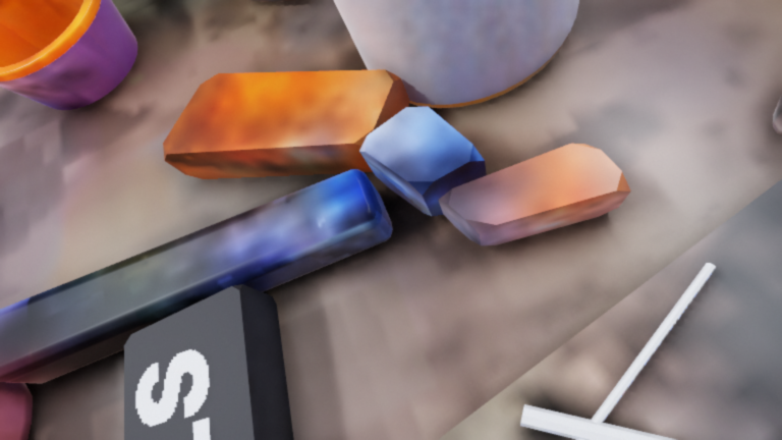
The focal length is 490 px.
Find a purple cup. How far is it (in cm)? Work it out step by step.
Position in the image: (80, 73)
Endpoints: (37, 101), (129, 27)
Apparent size = sqrt((129 - 37)**2 + (101 - 27)**2) = 118 px
True size ~ 4.3 cm
Depth = focal length * true size / apparent size = 490 * 4.3 / 118 = 17.9 cm
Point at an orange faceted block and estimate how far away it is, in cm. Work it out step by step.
Position in the image: (299, 112)
Endpoints: (284, 72), (287, 176)
Apparent size = sqrt((287 - 284)**2 + (176 - 72)**2) = 104 px
True size ~ 3.0 cm
Depth = focal length * true size / apparent size = 490 * 3.0 / 104 = 14.1 cm
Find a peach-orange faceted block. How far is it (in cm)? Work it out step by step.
Position in the image: (560, 182)
Endpoints: (457, 228), (617, 167)
Apparent size = sqrt((617 - 457)**2 + (228 - 167)**2) = 171 px
True size ~ 4.0 cm
Depth = focal length * true size / apparent size = 490 * 4.0 / 171 = 11.5 cm
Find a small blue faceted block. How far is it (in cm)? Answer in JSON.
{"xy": [411, 170], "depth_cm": 11.5}
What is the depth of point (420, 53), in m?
0.122
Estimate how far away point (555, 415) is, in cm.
9.9
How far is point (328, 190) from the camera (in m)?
0.126
